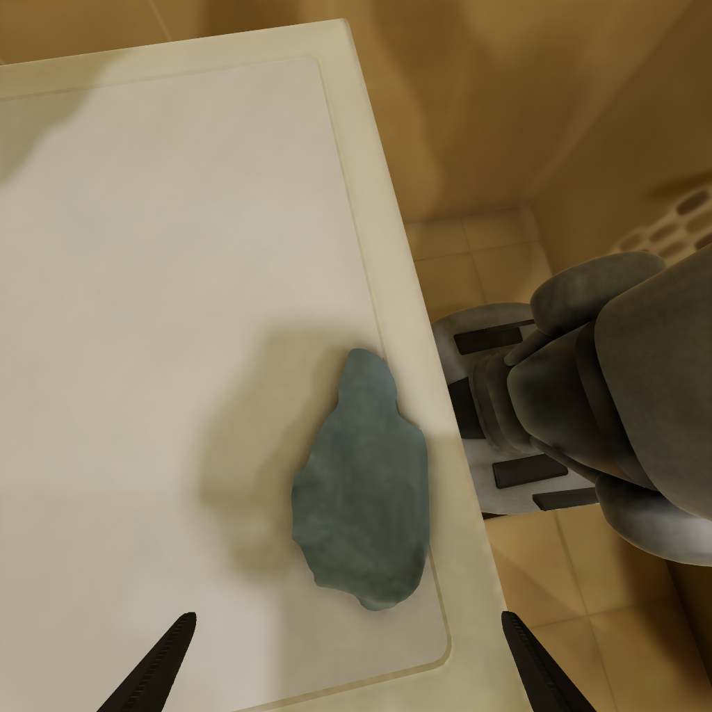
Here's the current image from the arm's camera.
**distance from camera to the cloth seen at (x=379, y=464) in centimetres? Leave out the unit.**
13.3

**Tell me the distance from the viewpoint to the point at (x=139, y=90). [centimetres] Leave out the unit.**
21.4

**how far between the cloth seen at (x=379, y=464) and the point at (x=605, y=78)
[centimetres] Leave out the unit.**
115.6

**Going by depth from the camera, is the point at (x=261, y=416) the nearer one relative to the point at (x=225, y=85)? Yes or no?**
Yes

**Estimate the camera's range to the point at (x=605, y=78). [centimetres] Leave out the unit.**
71.9

**Depth reading at the point at (x=387, y=417) in centimetres? Leave out the unit.**
14.5

**Q: distance between the point at (x=390, y=271) and the point at (x=706, y=96) in centimetres? Leave out the unit.**
97.5

